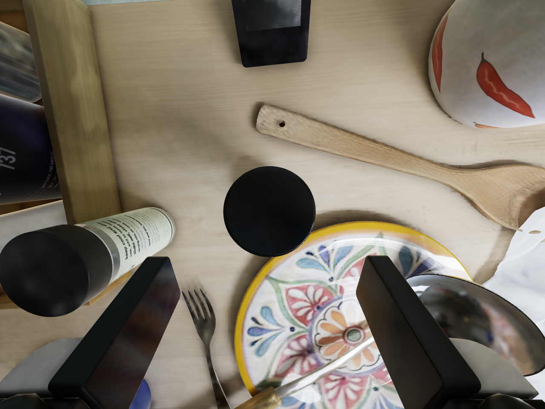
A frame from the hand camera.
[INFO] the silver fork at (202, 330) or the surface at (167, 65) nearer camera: The surface at (167, 65).
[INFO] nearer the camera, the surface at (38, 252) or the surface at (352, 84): The surface at (38, 252).
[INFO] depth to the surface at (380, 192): 21.3 centimetres.
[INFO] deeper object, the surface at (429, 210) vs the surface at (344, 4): The surface at (429, 210).
